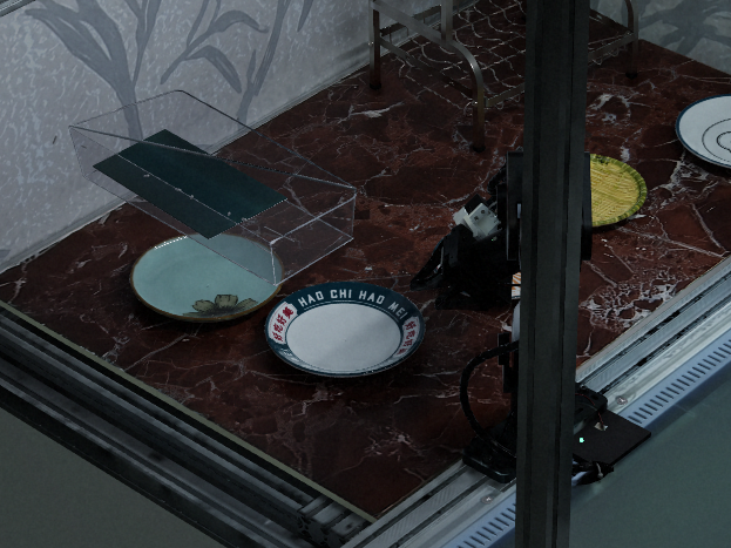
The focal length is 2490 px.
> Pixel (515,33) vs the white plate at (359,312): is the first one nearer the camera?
No
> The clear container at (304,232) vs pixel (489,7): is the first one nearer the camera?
Yes
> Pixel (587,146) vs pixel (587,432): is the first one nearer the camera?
No
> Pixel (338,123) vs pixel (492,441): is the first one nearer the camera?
No
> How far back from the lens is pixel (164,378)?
10.2 feet
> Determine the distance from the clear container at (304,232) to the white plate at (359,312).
1.8 feet
